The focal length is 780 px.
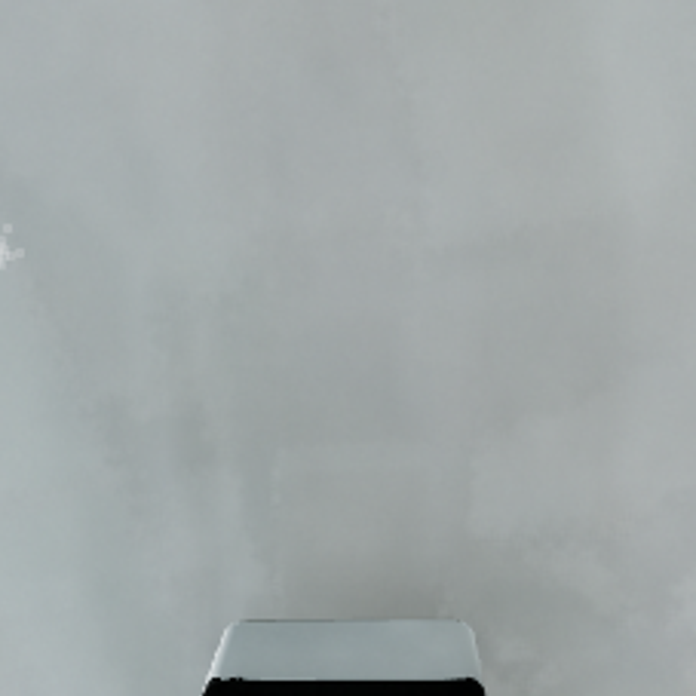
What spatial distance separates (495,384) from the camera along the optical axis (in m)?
0.184

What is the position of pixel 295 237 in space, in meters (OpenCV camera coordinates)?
(-0.011, -0.023, 0.179)

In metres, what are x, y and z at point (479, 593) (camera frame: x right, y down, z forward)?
(0.034, 0.064, 0.195)

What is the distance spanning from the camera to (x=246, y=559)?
0.639 ft

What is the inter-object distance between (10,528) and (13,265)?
0.213 ft

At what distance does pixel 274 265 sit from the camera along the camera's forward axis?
0.591ft

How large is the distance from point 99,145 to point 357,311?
65 millimetres

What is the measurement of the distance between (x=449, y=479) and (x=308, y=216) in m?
0.070

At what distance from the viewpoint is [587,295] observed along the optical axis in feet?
0.590

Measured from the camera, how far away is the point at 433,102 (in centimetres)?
17.3

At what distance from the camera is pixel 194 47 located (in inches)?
6.77

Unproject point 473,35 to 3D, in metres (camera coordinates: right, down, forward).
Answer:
(0.026, -0.063, 0.170)

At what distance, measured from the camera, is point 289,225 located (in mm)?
178

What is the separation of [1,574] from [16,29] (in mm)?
126

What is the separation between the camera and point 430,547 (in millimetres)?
193

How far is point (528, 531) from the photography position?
192 mm
